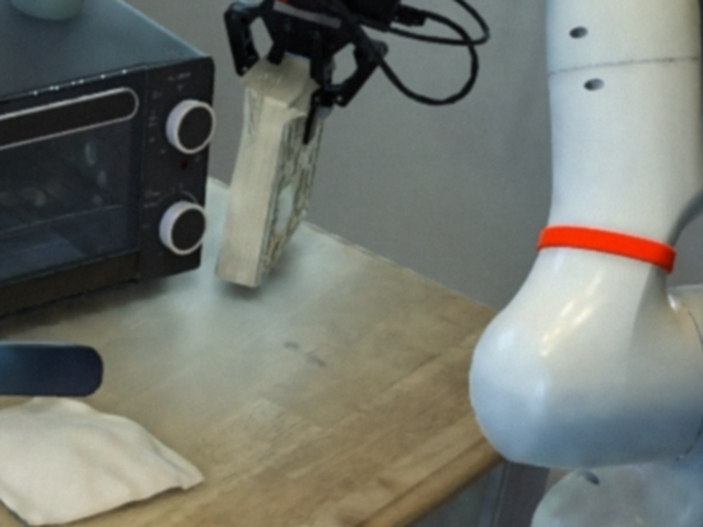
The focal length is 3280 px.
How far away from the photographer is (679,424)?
202.5 cm

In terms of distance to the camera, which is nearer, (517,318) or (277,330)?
(517,318)

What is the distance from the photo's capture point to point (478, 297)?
4.009 meters

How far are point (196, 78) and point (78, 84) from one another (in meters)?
0.125

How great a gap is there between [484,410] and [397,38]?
6.479 feet

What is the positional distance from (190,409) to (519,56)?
140.5cm

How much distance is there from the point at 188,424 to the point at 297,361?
14.9 cm

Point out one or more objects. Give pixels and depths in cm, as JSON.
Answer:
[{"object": "napkin holder", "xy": [293, 147], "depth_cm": 268.2}, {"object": "white napkin", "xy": [35, 470], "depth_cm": 241.8}]

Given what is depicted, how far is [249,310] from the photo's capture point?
2.707 metres

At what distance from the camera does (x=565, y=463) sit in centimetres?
202.1

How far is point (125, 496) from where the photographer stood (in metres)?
2.407

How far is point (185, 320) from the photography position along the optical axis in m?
2.673

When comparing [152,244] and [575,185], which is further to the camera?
[152,244]

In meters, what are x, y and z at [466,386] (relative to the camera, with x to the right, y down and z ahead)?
(0.093, 0.099, 2.662)

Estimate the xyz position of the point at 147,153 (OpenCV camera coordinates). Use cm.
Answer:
(-16.4, -8.8, 262.4)

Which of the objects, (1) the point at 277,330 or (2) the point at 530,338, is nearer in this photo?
(2) the point at 530,338

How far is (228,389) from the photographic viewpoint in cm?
258.8

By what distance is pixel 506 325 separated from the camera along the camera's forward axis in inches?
79.31
